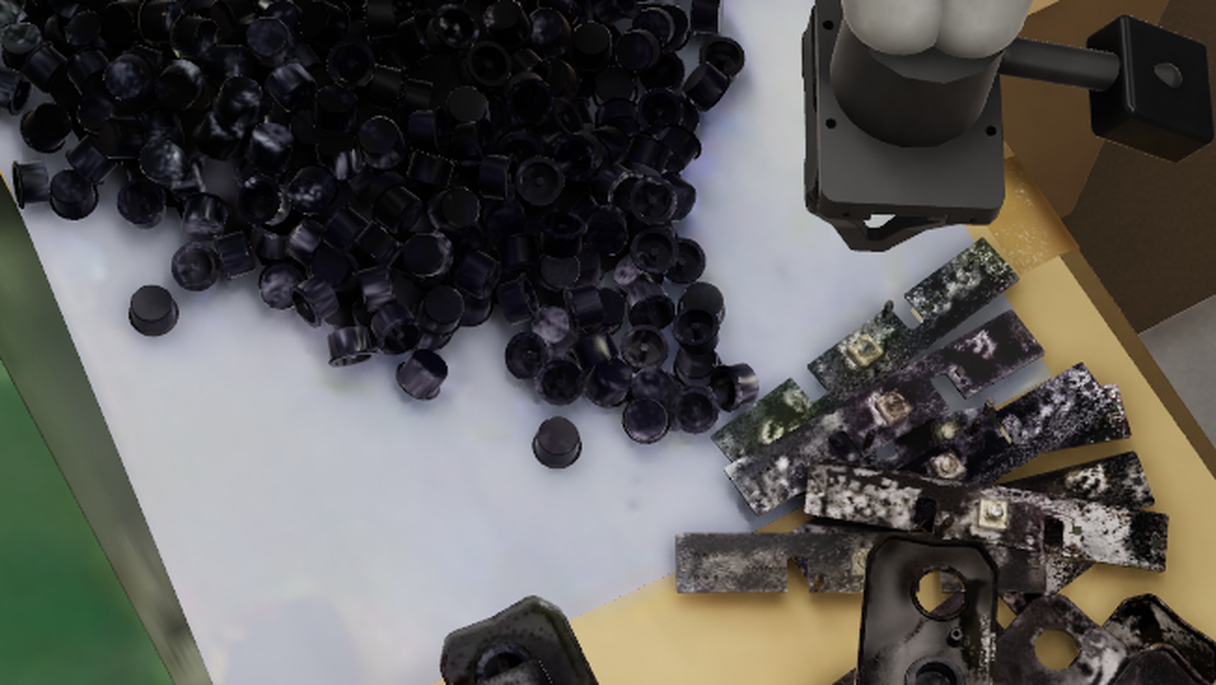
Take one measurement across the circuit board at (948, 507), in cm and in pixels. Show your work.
Actual size ≈ 15.2 cm
Edges: (807, 484), (1167, 544)
Size in pixels = √((1167 − 807)² + (544 − 484)²) = 365 px
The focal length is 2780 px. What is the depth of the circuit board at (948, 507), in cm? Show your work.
Depth = focal length × actual size ÷ size in pixels = 2780 × 15.2 ÷ 365 = 115.8 cm
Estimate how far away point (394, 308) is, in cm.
114.3
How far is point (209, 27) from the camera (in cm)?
116.8
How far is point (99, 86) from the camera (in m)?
1.173
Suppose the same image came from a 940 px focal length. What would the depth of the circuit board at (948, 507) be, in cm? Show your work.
Depth = focal length × actual size ÷ size in pixels = 940 × 15.2 ÷ 365 = 39.1 cm
